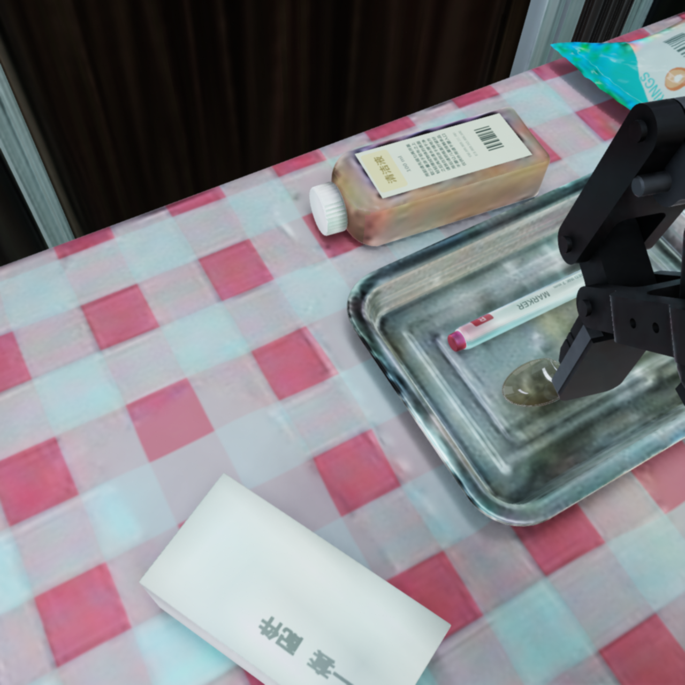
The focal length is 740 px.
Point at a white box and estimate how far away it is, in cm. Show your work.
Pixel: (302, 604)
Edge pixels: (249, 673), (334, 546)
Size in pixels = √((334 - 249)² + (673 - 546)²) = 153 px
Real size ≈ 6.9 cm
Depth = focal length × real size / size in pixels = 740 × 6.9 / 153 = 33.4 cm
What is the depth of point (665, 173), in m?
0.171
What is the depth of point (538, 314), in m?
0.472
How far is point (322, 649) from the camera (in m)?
0.322
